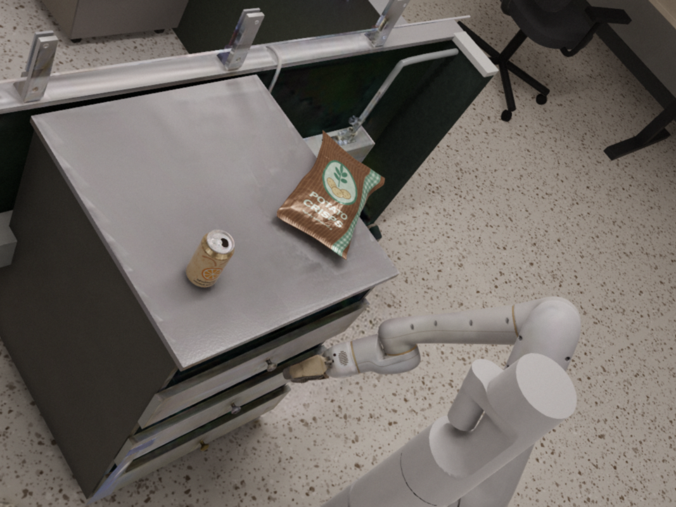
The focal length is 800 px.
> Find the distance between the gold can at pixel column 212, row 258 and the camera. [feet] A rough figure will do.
5
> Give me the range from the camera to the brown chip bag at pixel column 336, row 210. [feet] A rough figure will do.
6
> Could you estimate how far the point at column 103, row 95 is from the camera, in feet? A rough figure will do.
6
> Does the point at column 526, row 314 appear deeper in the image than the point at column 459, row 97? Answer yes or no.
no
